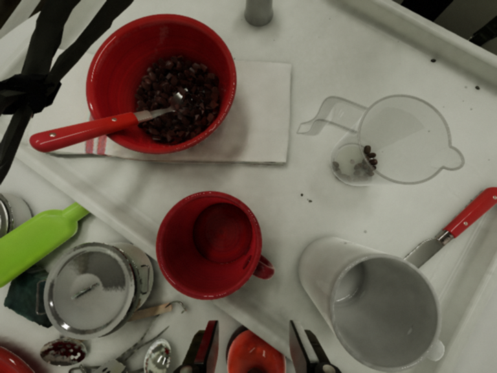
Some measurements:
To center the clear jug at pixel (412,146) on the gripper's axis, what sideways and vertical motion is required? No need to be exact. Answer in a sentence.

The gripper should go 17 centimetres to the right and 15 centimetres up.

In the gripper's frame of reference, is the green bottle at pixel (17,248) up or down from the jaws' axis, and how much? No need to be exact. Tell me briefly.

Should be 4 centimetres up.

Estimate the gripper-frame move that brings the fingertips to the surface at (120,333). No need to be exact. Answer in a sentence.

The fingertips will meet the surface at (120,333) after a gripper-frame move of 16 centimetres to the left, 7 centimetres down and 11 centimetres forward.

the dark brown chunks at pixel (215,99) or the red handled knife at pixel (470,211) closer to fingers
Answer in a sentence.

It's the dark brown chunks that's closer.

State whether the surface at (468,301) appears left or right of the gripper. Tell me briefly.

Right for the surface at (468,301).

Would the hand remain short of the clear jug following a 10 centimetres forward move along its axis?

No.

